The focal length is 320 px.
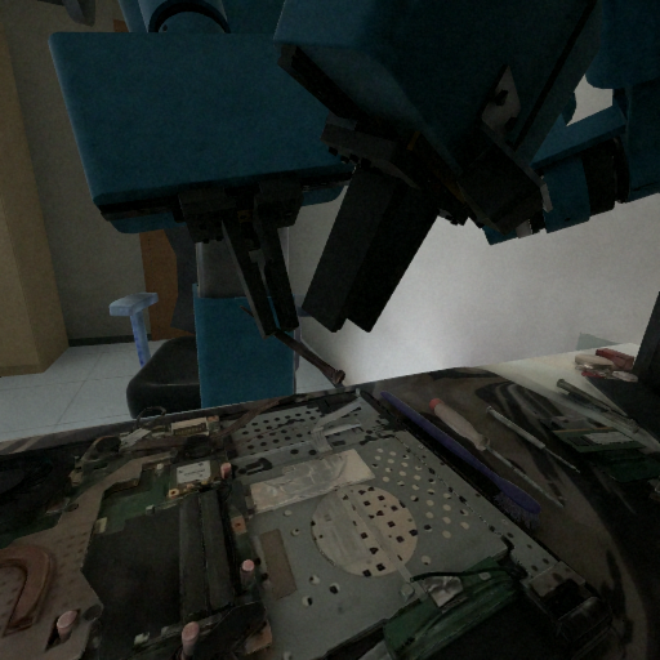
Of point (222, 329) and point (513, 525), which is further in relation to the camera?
point (222, 329)

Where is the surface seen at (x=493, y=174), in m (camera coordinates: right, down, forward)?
(0.058, -0.055, 0.113)

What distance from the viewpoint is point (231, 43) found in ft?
0.580

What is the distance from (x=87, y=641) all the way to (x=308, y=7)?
0.220 meters

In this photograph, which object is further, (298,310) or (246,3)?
(298,310)

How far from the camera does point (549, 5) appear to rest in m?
0.108

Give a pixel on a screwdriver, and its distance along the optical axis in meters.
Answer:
(313, 359), 0.175 meters

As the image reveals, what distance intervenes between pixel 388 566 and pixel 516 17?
0.226m

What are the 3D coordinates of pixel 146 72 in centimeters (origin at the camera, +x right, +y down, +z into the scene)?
(-9.3, -13.0, 16.2)

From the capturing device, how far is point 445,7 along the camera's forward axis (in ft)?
0.263

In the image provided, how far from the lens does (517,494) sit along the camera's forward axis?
0.687 ft

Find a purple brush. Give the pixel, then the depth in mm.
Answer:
(514, 500), 206 mm

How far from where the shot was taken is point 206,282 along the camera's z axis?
0.428m

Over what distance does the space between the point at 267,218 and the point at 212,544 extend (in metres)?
0.173

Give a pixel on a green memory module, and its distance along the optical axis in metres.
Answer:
(618,438), 0.283 metres

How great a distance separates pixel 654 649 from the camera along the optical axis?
145 millimetres

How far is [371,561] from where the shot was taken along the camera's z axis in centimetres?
16.2

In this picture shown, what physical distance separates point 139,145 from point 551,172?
0.340 meters

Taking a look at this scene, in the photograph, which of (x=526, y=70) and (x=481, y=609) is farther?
(x=481, y=609)

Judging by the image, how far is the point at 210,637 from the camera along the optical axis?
0.122 m
